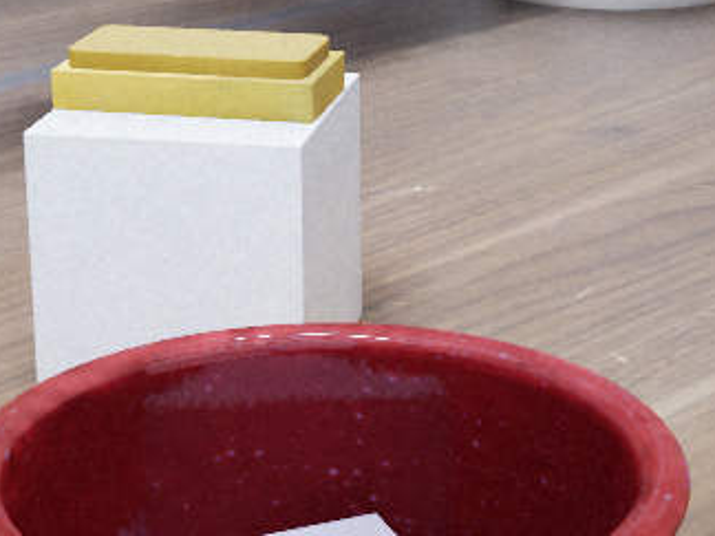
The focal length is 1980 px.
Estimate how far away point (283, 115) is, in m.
0.456
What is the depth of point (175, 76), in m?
0.461
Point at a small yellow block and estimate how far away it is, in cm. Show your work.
Location: (210, 69)
Endpoints: (55, 67), (344, 80)
Span in pixels = sqrt((344 - 55)^2 + (80 - 67)^2) = 289 px
Real span: about 6.9 cm
Depth = focal length * real span / span in pixels = 1980 * 6.9 / 289 = 47.3 cm
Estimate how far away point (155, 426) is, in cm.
28.7
